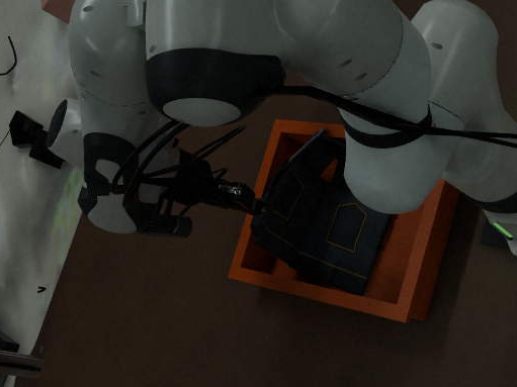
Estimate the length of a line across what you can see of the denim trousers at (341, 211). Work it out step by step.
Physical size ~ 20.0 cm
Endpoints: (272, 181), (386, 231)
Apparent size = sqrt((386 - 272)**2 + (231 - 181)**2) = 124 px
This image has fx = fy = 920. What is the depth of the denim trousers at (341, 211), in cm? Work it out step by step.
Distance = focal length * physical size / apparent size = 920 * 20.0 / 124 = 148.4 cm
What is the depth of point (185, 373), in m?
1.65
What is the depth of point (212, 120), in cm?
79.7
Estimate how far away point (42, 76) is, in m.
2.24
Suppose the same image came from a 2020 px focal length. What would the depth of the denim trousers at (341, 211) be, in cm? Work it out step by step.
Distance = focal length * physical size / apparent size = 2020 * 20.0 / 124 = 325.8 cm
